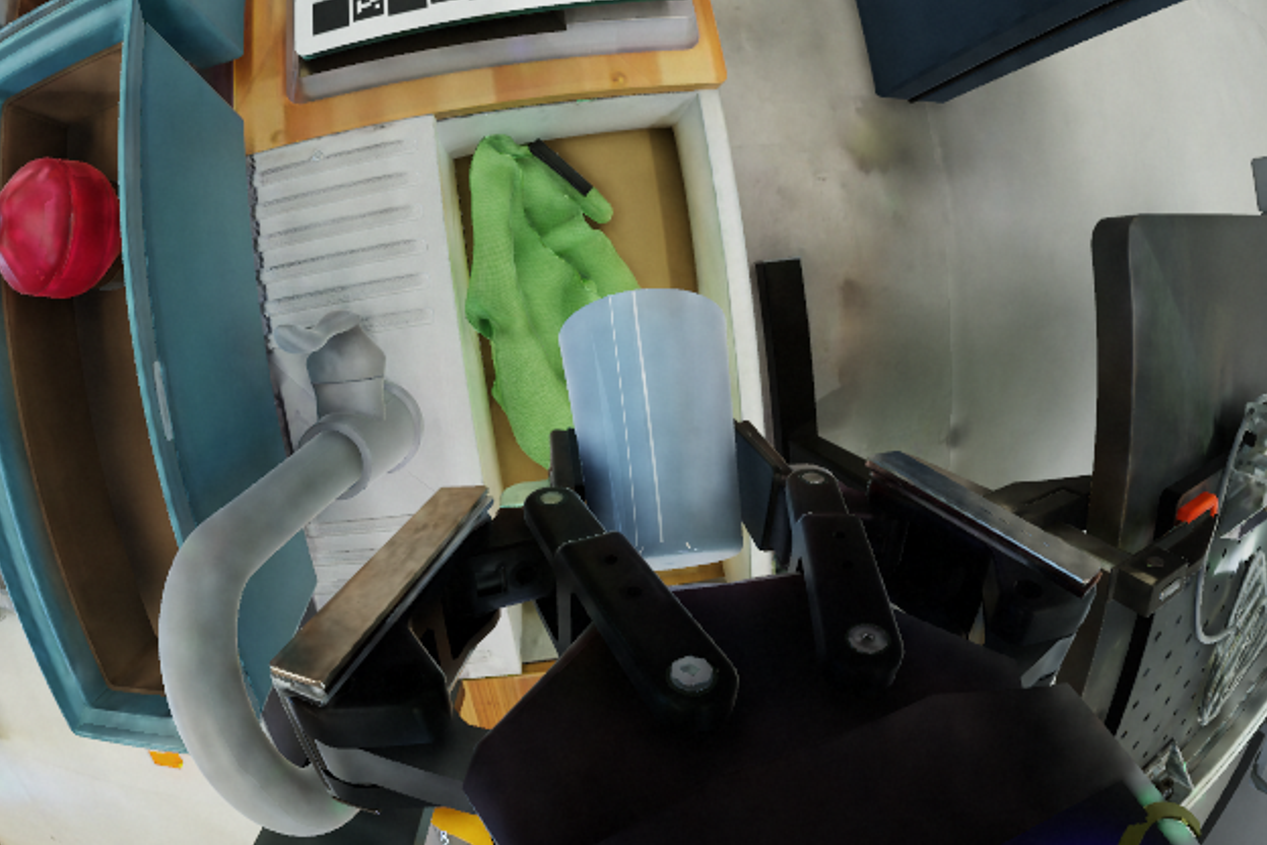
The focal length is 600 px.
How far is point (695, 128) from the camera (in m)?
0.33
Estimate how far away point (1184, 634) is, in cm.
19.5
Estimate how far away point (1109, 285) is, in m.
0.20
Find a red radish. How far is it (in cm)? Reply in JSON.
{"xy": [29, 234], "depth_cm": 12.9}
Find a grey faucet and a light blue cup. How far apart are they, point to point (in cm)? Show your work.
Grey faucet: pixel (210, 693), depth ≈ 9.9 cm
Light blue cup: pixel (648, 366), depth ≈ 14.4 cm
Difference across the image ≈ 12.0 cm
Depth difference = 14.4 - 9.9 = 4.5 cm
Straight-line distance = sqrt(difference across the image^2 + depth difference^2) = sqrt(12.0^2 + 4.5^2) = 12.8 cm
